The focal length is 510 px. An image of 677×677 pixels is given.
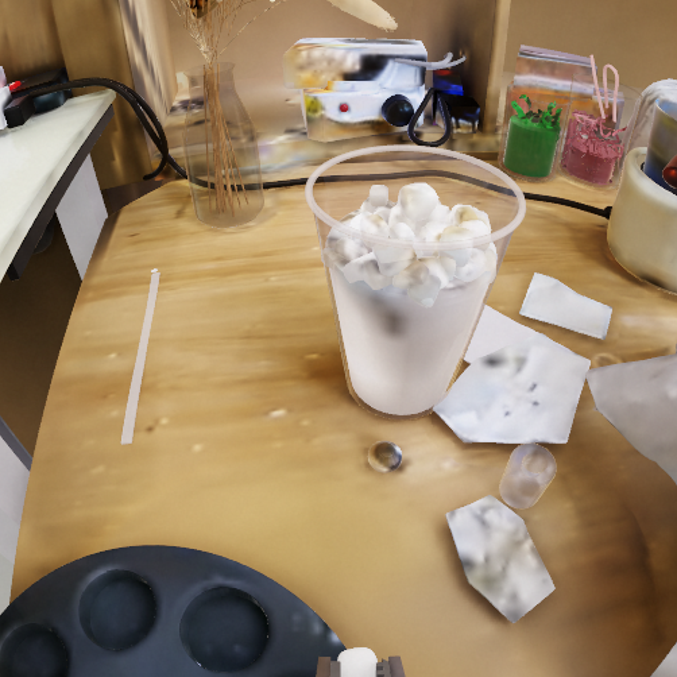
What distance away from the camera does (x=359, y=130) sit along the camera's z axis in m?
0.503

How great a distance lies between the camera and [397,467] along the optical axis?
24.9cm

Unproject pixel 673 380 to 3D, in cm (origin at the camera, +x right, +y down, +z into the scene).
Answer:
(15.1, 1.7, 19.7)

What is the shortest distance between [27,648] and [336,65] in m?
0.522

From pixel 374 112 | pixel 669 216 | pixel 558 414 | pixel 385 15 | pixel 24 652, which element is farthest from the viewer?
pixel 374 112

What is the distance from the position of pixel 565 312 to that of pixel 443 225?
0.508 ft

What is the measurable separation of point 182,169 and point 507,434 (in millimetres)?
400

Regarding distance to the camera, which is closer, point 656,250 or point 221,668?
point 221,668

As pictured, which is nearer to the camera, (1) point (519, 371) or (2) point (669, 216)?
(1) point (519, 371)

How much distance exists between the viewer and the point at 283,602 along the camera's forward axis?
0.187 meters

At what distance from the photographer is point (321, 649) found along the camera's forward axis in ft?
0.567

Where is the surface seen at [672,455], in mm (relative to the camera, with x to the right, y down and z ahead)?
(142, 47, 181)

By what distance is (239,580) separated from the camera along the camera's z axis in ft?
0.637

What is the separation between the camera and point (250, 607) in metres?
0.196

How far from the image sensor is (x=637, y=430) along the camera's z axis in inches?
8.00

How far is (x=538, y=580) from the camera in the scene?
7.66 inches

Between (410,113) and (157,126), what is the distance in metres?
0.250
